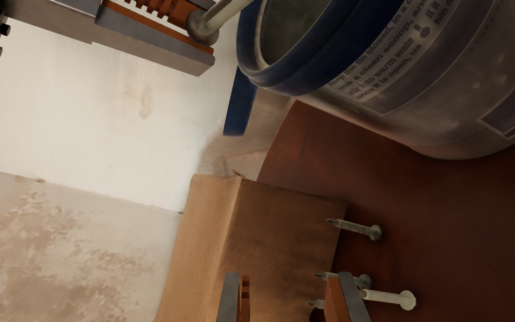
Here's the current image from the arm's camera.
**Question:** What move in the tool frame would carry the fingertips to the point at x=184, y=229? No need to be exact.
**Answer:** Left by 9 centimetres, down by 16 centimetres and forward by 23 centimetres.

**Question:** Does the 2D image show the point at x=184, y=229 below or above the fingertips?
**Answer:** Above.

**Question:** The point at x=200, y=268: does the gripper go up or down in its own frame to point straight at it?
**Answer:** Down.

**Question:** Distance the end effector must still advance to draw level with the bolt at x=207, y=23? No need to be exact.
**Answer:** Approx. 5 centimetres.

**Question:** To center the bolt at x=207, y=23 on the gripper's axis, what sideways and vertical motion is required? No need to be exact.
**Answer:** Left by 3 centimetres and up by 7 centimetres.

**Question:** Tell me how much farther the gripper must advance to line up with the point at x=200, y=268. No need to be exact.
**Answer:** Approx. 16 centimetres.

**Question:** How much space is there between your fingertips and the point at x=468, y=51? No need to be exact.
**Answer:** Approx. 14 centimetres.

